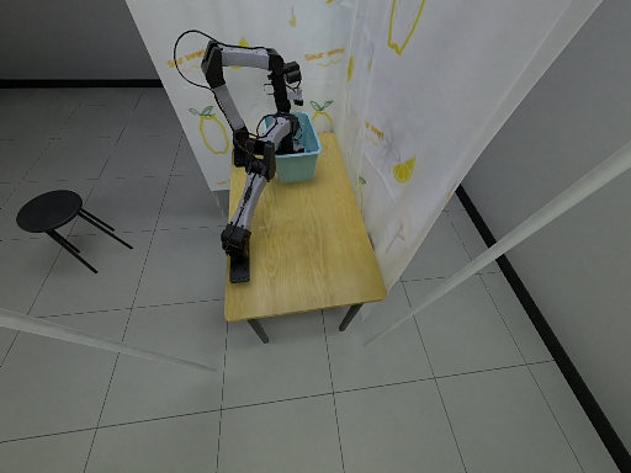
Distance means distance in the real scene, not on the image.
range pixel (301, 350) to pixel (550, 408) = 1.43 metres
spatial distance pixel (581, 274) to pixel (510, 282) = 0.44 metres
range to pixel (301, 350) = 1.43 metres
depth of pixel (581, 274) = 1.32 metres
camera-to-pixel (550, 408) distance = 1.34 metres
